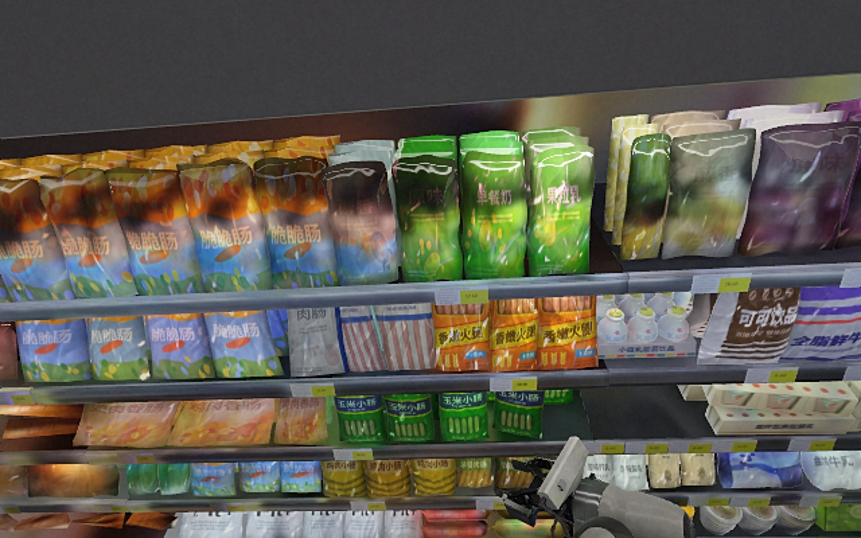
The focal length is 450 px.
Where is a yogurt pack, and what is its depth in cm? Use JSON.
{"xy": [751, 418], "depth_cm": 96.7}
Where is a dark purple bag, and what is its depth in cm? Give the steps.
Position in the image: (780, 211)
Edges: (787, 252), (814, 123)
Size in pixels = √((814 − 787)² + (252 − 123)²) = 132 px
Actual size ≈ 20.7 cm
Depth = focal length × actual size / size in pixels = 450 × 20.7 / 132 = 70.6 cm
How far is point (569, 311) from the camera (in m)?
0.864
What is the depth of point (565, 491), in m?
0.757
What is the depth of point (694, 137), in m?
0.708
